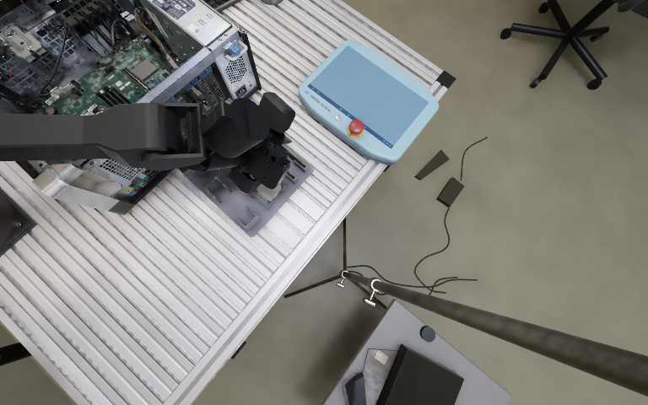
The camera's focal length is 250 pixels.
How wide is the teach pendant from the gripper's point of view, in centimetres? 29 cm
distance from camera to the dark angular block, in centimetres? 71 cm
